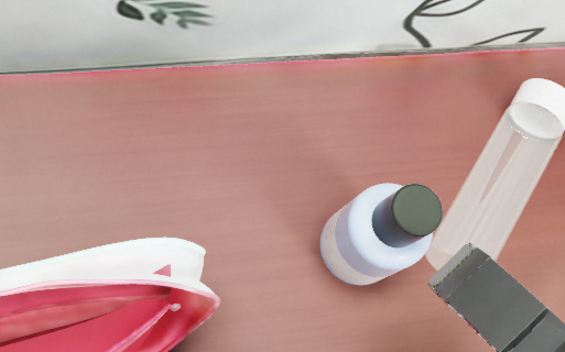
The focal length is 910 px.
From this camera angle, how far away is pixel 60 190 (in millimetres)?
490

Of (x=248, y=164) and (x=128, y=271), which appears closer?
(x=128, y=271)

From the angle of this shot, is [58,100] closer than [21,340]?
No

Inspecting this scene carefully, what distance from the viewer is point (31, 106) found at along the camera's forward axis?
49.9 centimetres

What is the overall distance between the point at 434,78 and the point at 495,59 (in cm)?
4.5

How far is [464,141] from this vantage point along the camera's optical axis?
557 millimetres

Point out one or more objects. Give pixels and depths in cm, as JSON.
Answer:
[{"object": "blue bottle", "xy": [352, 254], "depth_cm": 47.0}, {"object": "clear bottle", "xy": [531, 128], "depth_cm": 52.9}]

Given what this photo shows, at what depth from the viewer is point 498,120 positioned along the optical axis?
56.7 centimetres

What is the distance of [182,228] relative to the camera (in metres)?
0.501

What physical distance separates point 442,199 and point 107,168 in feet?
0.648

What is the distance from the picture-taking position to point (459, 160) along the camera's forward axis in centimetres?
55.3

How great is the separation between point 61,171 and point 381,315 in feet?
0.643

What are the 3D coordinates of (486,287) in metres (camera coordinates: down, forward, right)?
(0.044, 0.359, 0.080)

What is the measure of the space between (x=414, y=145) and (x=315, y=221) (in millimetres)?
80

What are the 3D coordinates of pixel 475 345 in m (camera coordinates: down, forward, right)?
(0.098, 0.524, 0.110)

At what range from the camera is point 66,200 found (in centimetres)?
49.0

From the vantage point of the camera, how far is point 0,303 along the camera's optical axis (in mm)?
361

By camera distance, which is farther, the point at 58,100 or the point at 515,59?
the point at 515,59
